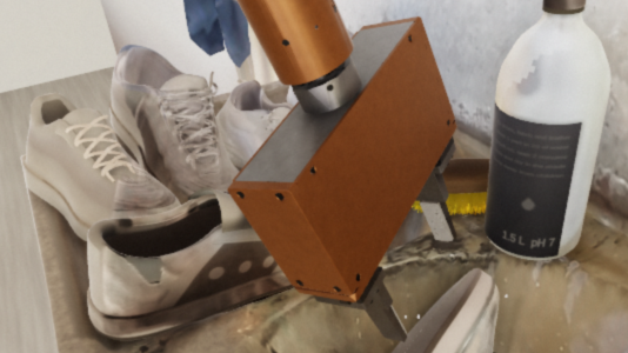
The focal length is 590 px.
What width must the gripper clear to close on the white bottle at x=563, y=100?
[a] 18.7 centimetres
[b] 9.2 centimetres
Answer: b
In this image, which is closer: the white bottle at x=563, y=100 or the beige running shoe at x=68, y=172?
[a] the white bottle
[b] the beige running shoe
Answer: a
How long does the white bottle at x=563, y=100 measure from end to end?
[a] 13.4 centimetres
[b] 8.0 centimetres
[c] 22.4 centimetres
[d] 37.6 centimetres
Answer: c
